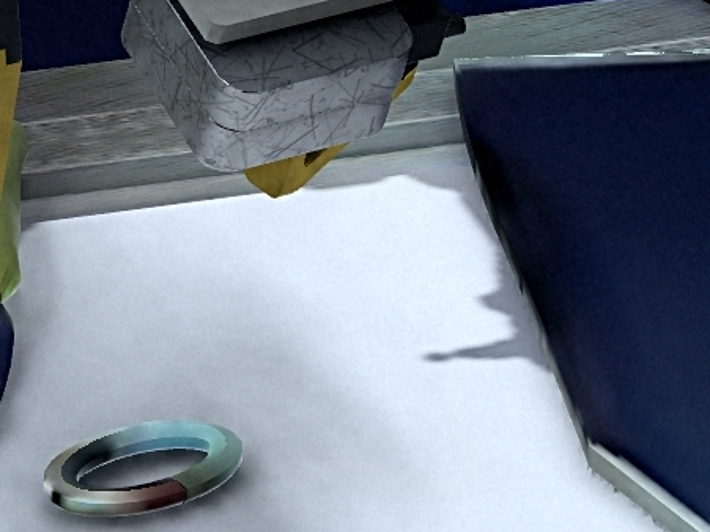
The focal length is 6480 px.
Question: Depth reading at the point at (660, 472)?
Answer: 4.4 ft

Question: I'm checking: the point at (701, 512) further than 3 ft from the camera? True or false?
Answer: True

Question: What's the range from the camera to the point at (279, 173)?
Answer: 4.3 ft

